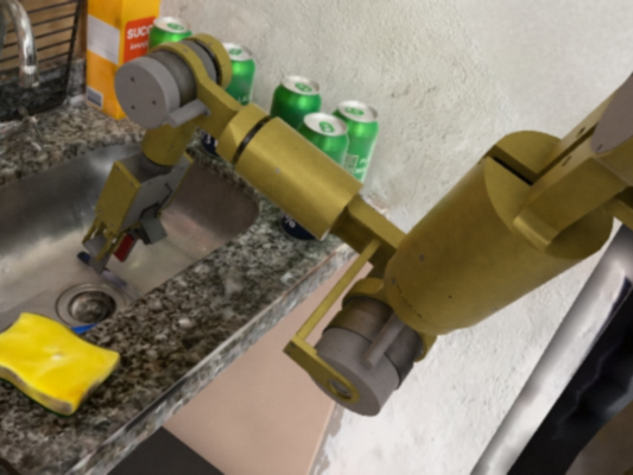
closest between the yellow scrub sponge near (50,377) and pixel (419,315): pixel (419,315)
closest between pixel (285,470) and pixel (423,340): pixel (423,340)
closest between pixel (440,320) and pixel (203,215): pixel (440,320)
